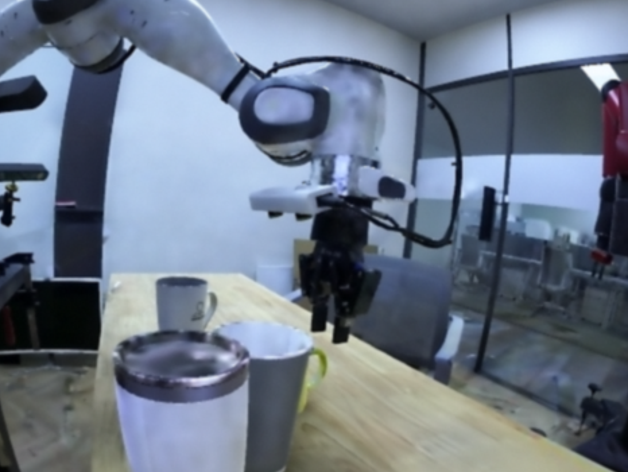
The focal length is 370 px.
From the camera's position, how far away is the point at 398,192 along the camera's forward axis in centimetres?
41.5

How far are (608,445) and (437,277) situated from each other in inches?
37.80

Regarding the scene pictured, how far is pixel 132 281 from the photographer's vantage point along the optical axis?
111.3 centimetres

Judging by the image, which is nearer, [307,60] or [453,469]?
[453,469]

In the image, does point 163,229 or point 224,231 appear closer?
point 163,229

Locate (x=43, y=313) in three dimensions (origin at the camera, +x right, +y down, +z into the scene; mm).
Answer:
(-1496, 368, 1633)

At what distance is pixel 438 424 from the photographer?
413 mm

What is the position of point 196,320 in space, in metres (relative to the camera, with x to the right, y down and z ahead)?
(-0.181, 0.125, 0.536)

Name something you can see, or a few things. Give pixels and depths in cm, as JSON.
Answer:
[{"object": "white tumbler", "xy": [162, 422], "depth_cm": 16.0}, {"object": "white mug", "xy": [183, 306], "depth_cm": 52.0}]

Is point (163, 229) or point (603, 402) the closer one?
point (603, 402)

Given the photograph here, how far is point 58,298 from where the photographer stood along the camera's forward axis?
1673mm

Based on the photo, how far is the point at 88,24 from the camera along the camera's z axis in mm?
426

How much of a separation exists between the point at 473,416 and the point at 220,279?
1015mm

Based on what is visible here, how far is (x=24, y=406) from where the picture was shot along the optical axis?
1230mm

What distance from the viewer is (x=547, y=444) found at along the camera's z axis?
35.0cm

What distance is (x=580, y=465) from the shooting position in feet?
0.966

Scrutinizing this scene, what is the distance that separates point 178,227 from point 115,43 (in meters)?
1.797

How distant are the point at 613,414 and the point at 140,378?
6.207 ft
